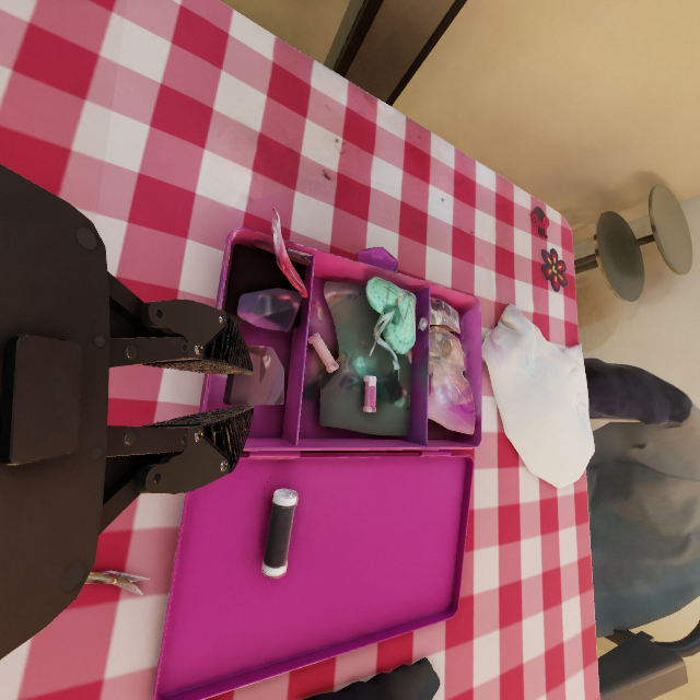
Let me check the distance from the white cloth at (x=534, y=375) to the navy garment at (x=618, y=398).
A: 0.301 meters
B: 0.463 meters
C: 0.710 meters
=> B
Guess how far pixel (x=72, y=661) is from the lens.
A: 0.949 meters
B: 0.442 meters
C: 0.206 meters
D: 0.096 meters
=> C
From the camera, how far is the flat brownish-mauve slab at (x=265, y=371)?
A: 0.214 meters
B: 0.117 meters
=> A
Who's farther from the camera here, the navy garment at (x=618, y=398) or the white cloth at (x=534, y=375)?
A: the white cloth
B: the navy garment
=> B
